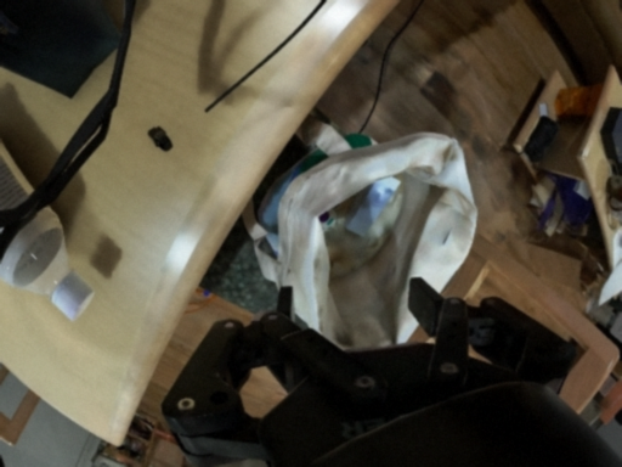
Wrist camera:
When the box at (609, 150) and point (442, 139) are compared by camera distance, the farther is the box at (609, 150).
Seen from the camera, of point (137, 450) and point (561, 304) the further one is point (137, 450).
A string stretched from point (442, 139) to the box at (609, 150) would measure 904 mm.
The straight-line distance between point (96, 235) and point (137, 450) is 1885 mm.
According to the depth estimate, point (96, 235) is 162 mm from the camera.
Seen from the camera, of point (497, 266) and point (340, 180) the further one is point (497, 266).
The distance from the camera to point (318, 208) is 237 mm.
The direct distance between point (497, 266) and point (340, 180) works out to 374 mm.
